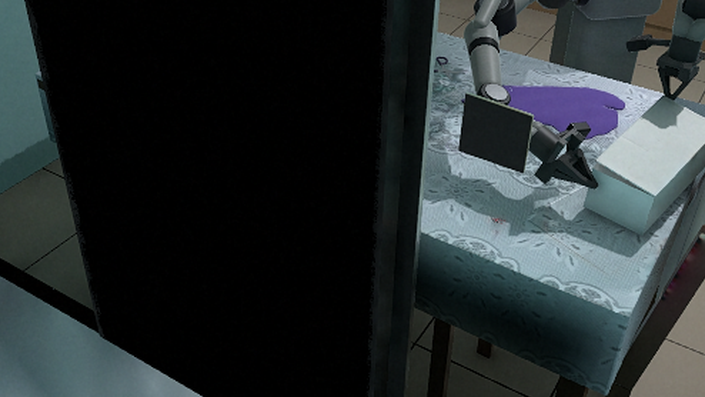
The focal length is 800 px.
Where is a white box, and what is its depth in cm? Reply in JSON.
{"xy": [638, 187], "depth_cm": 143.7}
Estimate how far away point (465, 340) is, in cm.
225.0
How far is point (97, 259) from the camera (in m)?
2.04
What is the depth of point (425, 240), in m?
1.48
